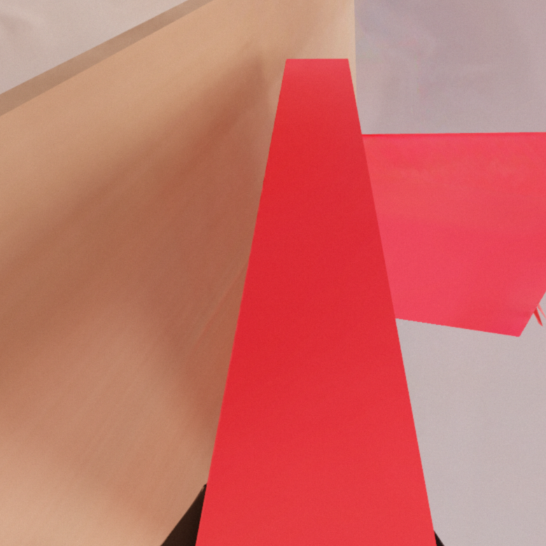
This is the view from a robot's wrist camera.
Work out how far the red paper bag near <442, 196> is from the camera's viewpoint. Around 46.2 centimeters
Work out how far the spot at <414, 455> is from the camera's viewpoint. Around 6.7 centimeters
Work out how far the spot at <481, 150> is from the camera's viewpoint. Around 47.1 centimeters
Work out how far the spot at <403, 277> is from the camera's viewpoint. Around 59.2 centimeters
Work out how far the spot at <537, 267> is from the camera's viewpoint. Around 47.3 centimeters
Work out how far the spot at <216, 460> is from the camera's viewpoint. Around 7.0 centimeters
